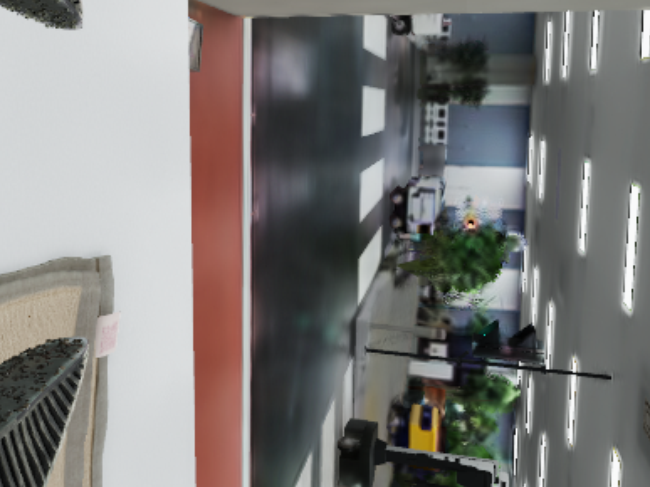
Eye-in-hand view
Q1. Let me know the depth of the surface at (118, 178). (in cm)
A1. 46 cm.

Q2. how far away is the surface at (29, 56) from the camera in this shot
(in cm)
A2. 35 cm.

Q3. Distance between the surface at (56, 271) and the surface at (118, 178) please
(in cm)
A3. 10 cm.

